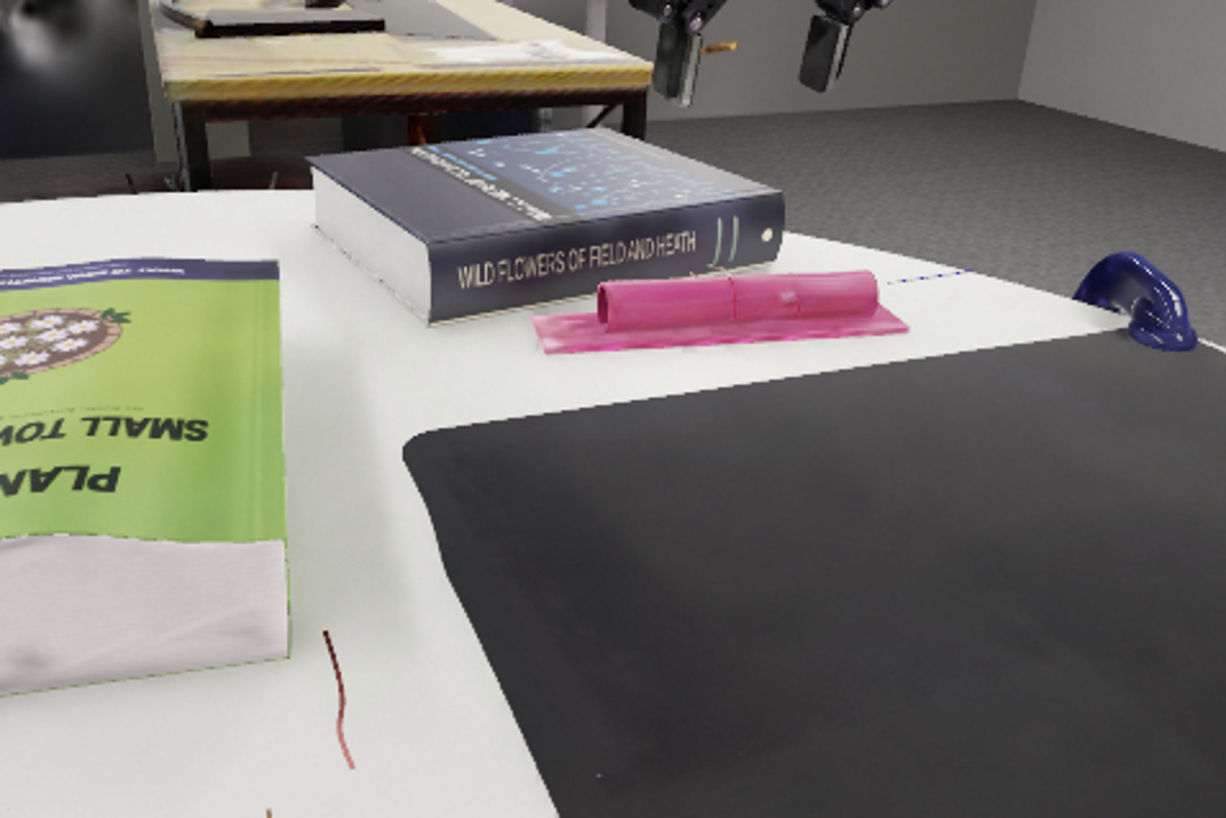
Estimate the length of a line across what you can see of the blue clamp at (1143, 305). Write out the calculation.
Physical span ≈ 3.5 cm
Edge pixels: (1128, 329), (1165, 274)
Apparent span = √((1165 − 1128)² + (329 − 274)²) = 66 px
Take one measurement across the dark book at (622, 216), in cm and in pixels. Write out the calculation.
Physical span ≈ 28.4 cm
Edge pixels: (330, 245), (784, 200)
Apparent span = √((784 − 330)² + (245 − 200)²) = 456 px
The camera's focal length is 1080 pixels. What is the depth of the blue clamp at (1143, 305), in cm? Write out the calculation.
Distance = focal length × physical span ÷ apparent span = 1080 × 3.5 ÷ 66 = 57.3 cm
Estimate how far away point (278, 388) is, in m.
0.408
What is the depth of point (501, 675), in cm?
32.6
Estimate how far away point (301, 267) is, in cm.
66.2
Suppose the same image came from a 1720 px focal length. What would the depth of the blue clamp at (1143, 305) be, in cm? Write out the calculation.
Distance = focal length × physical span ÷ apparent span = 1720 × 3.5 ÷ 66 = 91.2 cm
